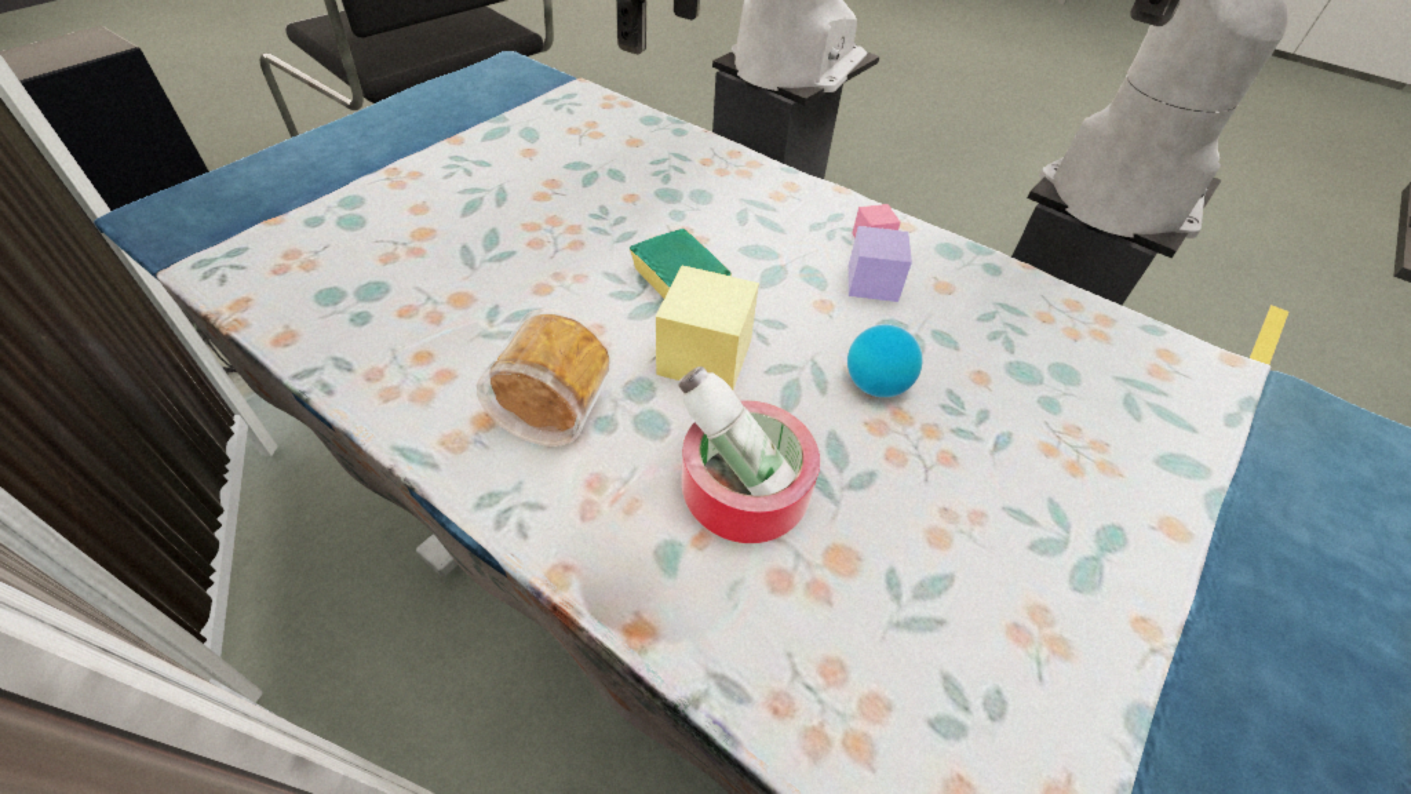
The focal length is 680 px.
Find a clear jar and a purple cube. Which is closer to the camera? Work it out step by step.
Clear jar: at (573, 345), depth ≈ 50.8 cm
Purple cube: at (871, 252), depth ≈ 64.7 cm
Comparison: 50.8 < 64.7
Closer to the camera: clear jar
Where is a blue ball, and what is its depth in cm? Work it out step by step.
Position in the image: (871, 368)
Edge pixels: (847, 360), (922, 360)
Apparent span = 922 - 847 = 75 px
Real span ≈ 6.1 cm
Distance from the camera = focal length * real span / apparent span = 680 * 6.1 / 75 = 55.3 cm
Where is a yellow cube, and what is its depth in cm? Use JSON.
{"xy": [695, 301], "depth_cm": 55.9}
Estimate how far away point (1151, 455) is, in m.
0.566
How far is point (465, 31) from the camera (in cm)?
162.3
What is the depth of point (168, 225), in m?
0.706
